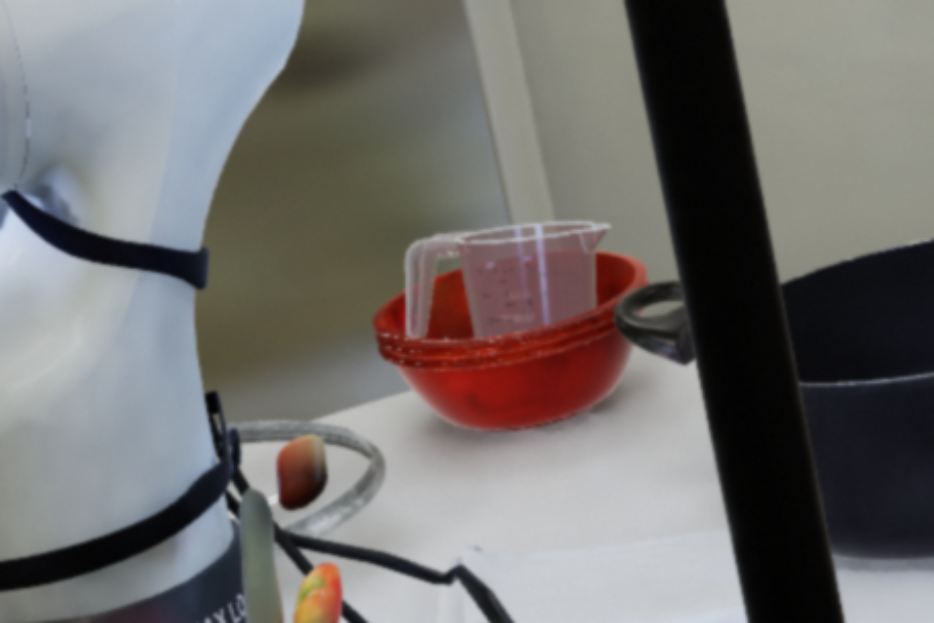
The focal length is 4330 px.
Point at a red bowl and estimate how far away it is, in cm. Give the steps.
Pixel: (595, 374)
Opposite edges: (416, 391), (626, 369)
Size in the image = √((626 - 416)² + (391 - 369)²) = 211 px
Actual size ≈ 12.3 cm
Depth = focal length × actual size / size in the image = 4330 × 12.3 / 211 = 252.4 cm
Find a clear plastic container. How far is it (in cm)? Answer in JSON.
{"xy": [543, 259], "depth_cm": 249.9}
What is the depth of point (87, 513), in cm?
146.2
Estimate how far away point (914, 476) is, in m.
2.133
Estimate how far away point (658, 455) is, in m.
2.429
